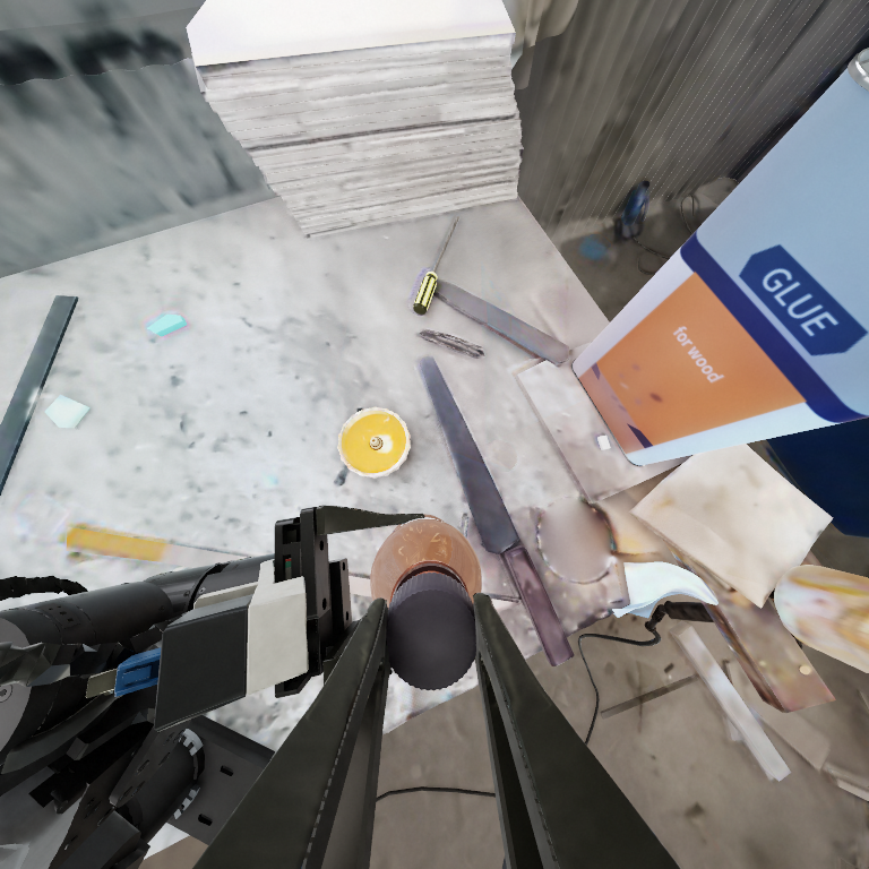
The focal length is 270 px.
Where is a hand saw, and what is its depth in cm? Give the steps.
Location: (484, 501)
Edges: (420, 360), (505, 549)
Size in pixels = √((505 − 420)² + (549 − 360)²) = 207 px
Real size ≈ 30.4 cm
Depth = focal length × real size ÷ size in pixels = 270 × 30.4 ÷ 207 = 39.7 cm
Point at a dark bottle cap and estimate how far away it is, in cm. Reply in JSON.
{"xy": [419, 610], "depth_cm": 8.2}
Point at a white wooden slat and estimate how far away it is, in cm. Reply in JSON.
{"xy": [691, 652], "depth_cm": 116.9}
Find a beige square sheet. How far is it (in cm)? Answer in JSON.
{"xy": [742, 497], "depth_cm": 34.6}
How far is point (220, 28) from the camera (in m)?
0.351
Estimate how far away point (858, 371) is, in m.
0.164
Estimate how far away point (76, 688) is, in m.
0.112
